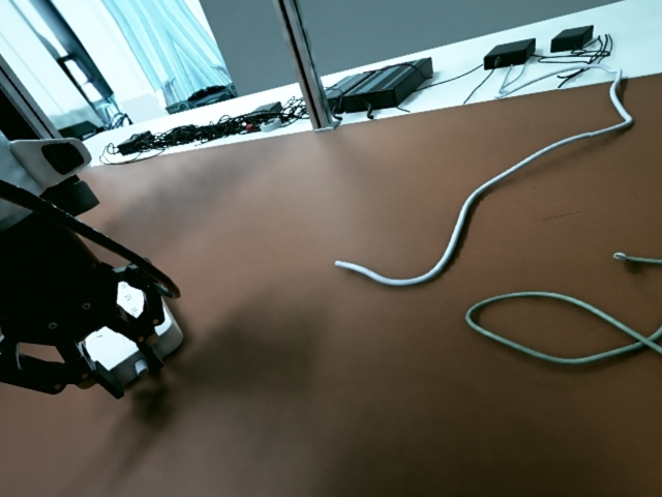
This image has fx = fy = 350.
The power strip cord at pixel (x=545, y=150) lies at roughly 438 mm from the camera.
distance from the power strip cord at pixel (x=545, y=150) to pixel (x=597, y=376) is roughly 305 mm
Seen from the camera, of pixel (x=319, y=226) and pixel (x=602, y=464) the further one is pixel (x=319, y=226).
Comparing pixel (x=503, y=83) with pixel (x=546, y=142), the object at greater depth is pixel (x=503, y=83).
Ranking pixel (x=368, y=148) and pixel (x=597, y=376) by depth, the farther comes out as pixel (x=368, y=148).
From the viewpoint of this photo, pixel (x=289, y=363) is 311 mm away.
